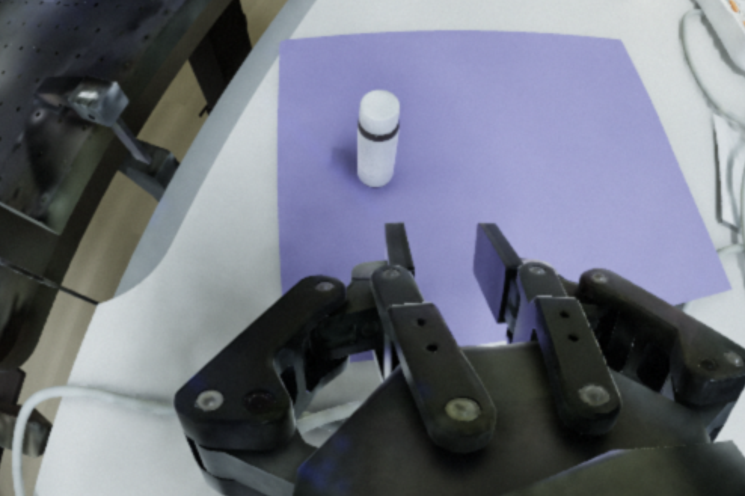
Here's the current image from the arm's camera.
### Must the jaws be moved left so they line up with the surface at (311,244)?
Yes

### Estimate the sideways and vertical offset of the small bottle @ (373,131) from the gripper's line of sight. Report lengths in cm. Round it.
left by 2 / up by 3

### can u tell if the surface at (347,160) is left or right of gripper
left

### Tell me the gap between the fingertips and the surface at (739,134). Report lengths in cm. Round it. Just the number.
39

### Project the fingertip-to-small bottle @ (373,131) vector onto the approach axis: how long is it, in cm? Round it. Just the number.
9

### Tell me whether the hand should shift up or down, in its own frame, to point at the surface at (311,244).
down

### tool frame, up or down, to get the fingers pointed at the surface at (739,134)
up

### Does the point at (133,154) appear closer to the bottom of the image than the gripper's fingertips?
No

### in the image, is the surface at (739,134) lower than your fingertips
No

